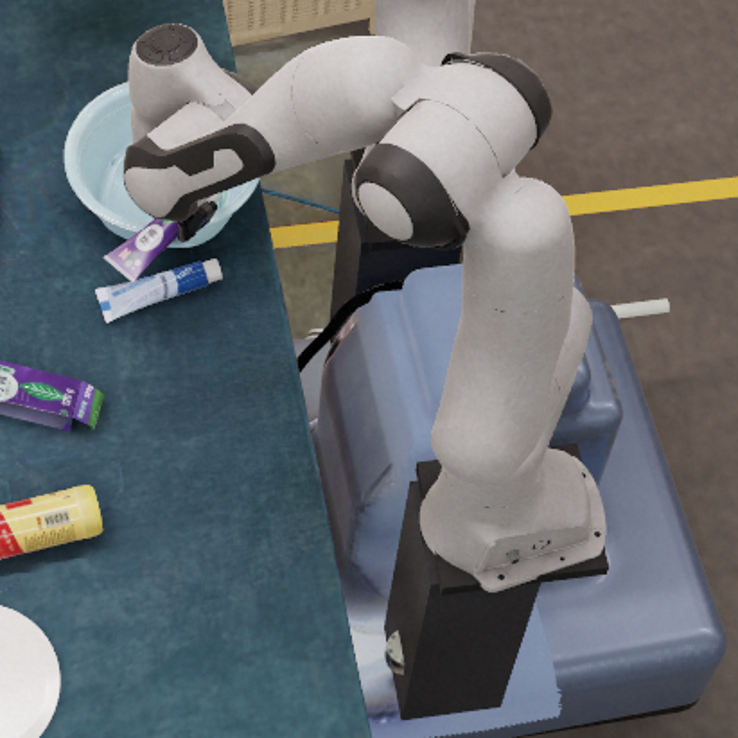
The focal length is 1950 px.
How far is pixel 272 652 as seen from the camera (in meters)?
2.274

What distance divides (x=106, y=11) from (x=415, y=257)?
57.9cm

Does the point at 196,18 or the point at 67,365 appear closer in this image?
the point at 67,365

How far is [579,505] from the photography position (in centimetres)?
230.6

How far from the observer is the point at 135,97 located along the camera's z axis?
2.161 metres

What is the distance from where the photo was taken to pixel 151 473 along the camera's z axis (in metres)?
2.385

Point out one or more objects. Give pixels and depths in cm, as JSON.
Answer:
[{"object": "toothpaste tube", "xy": [126, 261], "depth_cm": 237.8}]

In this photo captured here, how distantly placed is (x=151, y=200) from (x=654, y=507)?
3.656 ft

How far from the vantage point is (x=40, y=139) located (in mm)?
2639

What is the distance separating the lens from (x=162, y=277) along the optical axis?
8.206 ft

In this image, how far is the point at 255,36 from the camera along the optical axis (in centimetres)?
365.5

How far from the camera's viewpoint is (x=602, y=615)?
2811 mm

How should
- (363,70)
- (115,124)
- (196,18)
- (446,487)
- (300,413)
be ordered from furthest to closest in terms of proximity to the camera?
1. (196,18)
2. (115,124)
3. (300,413)
4. (446,487)
5. (363,70)

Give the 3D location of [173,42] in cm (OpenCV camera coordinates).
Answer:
(-21.4, -35.7, 212.0)

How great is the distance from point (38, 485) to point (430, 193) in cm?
80.1

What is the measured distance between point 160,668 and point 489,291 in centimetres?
66.4

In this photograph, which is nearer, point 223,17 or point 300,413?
point 300,413

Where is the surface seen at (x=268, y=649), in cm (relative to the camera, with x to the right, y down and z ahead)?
(-11.7, 32.4, 227.6)
